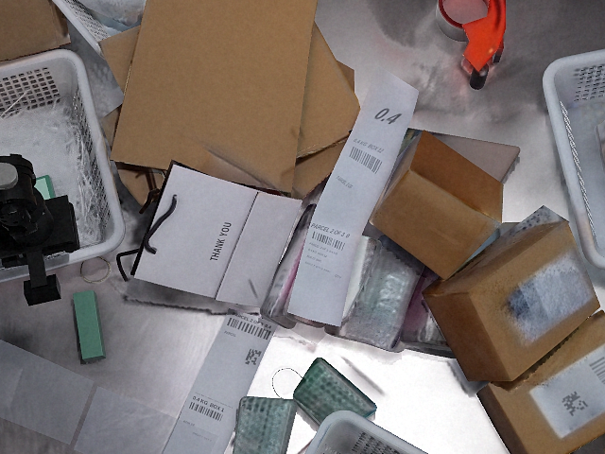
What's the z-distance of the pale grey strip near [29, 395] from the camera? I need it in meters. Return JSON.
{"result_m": 2.04}
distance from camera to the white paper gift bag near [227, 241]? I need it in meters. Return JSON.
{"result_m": 1.97}
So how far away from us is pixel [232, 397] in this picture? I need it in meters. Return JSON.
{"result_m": 2.04}
